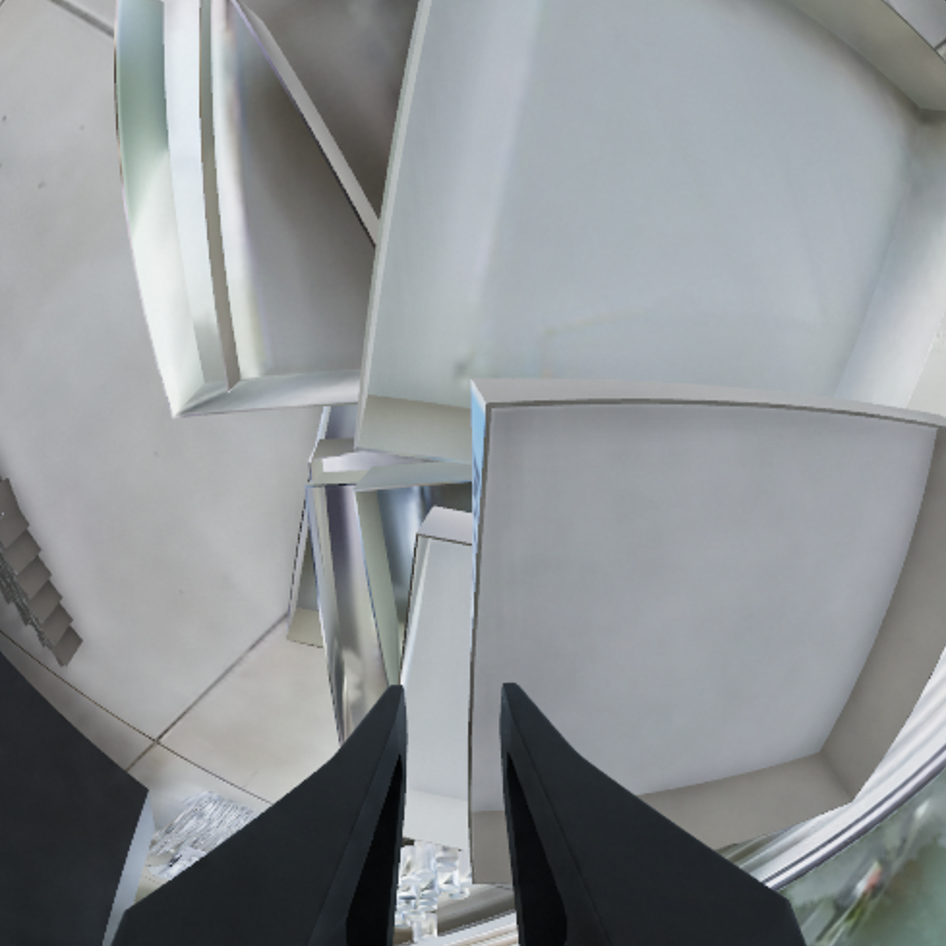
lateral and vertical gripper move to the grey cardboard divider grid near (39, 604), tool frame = Left 26.9 centimetres and down 7.9 centimetres.
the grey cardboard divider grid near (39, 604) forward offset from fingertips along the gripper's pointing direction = 13.5 centimetres.
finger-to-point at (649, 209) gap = 12.3 centimetres.
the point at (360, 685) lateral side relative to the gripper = Left.
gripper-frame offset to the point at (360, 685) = Left 4.3 centimetres, down 9.7 centimetres and forward 11.1 centimetres.
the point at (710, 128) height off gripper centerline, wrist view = Up 13.2 centimetres.
